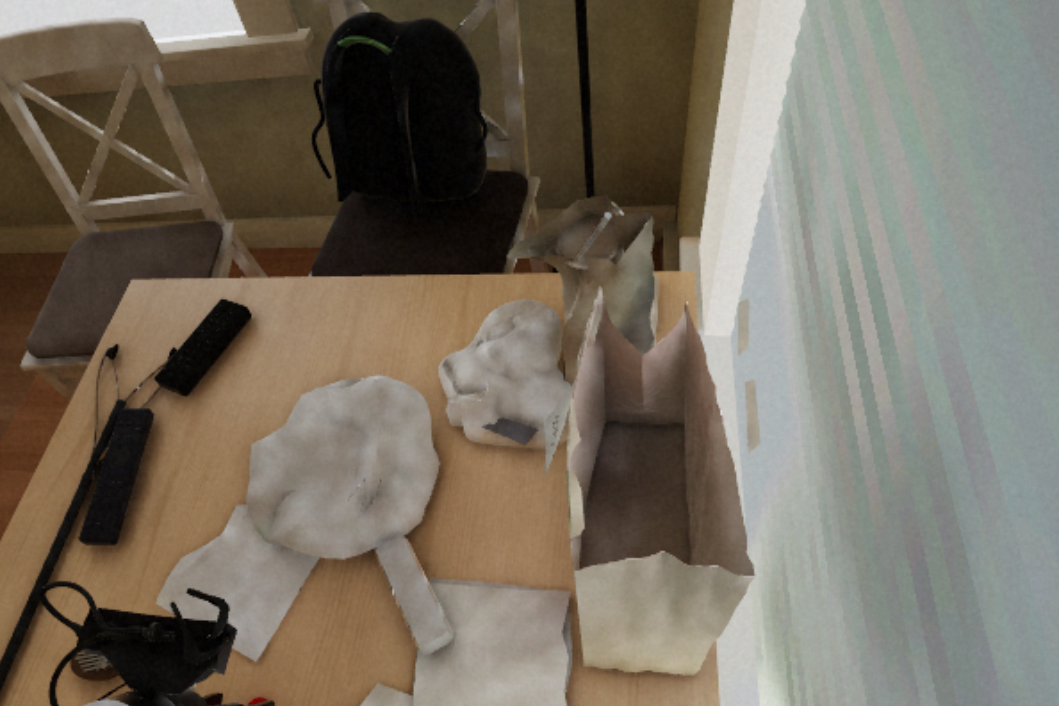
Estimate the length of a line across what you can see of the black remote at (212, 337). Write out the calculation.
Physical size ≈ 16.5 cm
Opposite edges: (167, 390), (240, 305)
Size in the image = √((240 - 167)² + (390 - 305)²) = 112 px
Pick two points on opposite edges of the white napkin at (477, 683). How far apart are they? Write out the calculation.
Physical size ≈ 15.5 cm
Opposite edges: (415, 674), (565, 697)
Size in the image = √((565 - 415)² + (697 - 674)²) = 152 px
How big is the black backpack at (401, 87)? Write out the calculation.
Physical size ≈ 36.4 cm
Opposite edges: (396, 201), (405, 21)
Size in the image = √((405 - 396)² + (201 - 21)²) = 180 px
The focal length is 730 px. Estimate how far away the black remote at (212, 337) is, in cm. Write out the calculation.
Depth = focal length × physical size / size in the image = 730 × 16.5 / 112 = 107.5 cm
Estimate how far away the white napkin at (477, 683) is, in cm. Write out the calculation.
Depth = focal length × physical size / size in the image = 730 × 15.5 / 152 = 74.4 cm
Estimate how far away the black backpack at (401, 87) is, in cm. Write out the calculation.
Depth = focal length × physical size / size in the image = 730 × 36.4 / 180 = 147.6 cm
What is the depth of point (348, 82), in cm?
135.7
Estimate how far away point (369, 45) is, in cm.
131.8
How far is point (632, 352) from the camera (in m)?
0.657
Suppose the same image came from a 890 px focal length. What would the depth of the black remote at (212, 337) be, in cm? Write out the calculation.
Depth = focal length × physical size / size in the image = 890 × 16.5 / 112 = 131.1 cm
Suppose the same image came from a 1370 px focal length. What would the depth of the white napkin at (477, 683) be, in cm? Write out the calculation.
Depth = focal length × physical size / size in the image = 1370 × 15.5 / 152 = 139.7 cm
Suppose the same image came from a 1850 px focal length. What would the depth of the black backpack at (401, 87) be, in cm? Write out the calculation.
Depth = focal length × physical size / size in the image = 1850 × 36.4 / 180 = 374.1 cm
